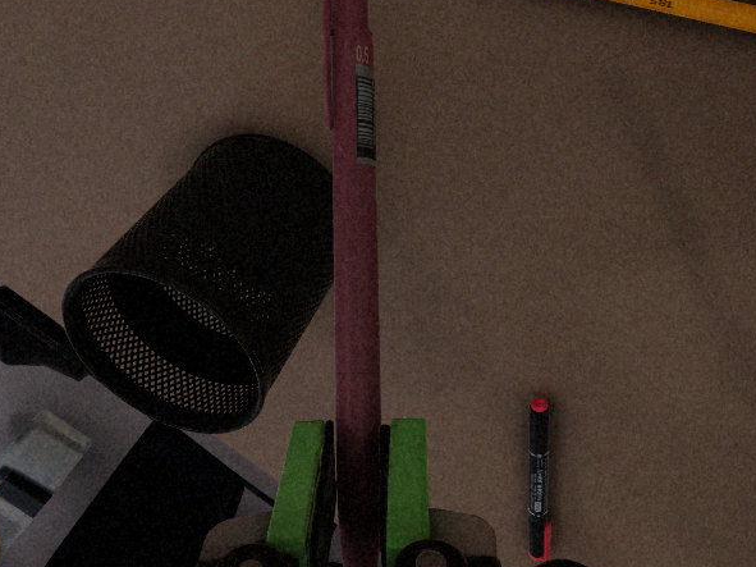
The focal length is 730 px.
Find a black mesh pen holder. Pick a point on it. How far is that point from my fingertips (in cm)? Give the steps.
Where the fingertips would meet: pixel (360, 458), depth ≈ 16.0 cm
Black mesh pen holder: pixel (221, 197), depth ≈ 27.5 cm
Ahead = object depth − fingertip depth = 27.5 − 16.0 = 11.5 cm
Right of the fingertips ≈ -5.6 cm
Down from the fingertips ≈ -7.6 cm
Total distance = √(ahead² + right² + down²) = √(11.5² + (-5.6)² + (-7.6)²) = 14.9 cm
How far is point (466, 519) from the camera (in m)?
0.13
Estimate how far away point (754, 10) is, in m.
0.22
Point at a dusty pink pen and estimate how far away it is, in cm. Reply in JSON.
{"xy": [353, 316], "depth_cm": 15.6}
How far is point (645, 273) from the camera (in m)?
0.29
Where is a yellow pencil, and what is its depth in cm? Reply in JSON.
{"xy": [714, 14], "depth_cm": 21.9}
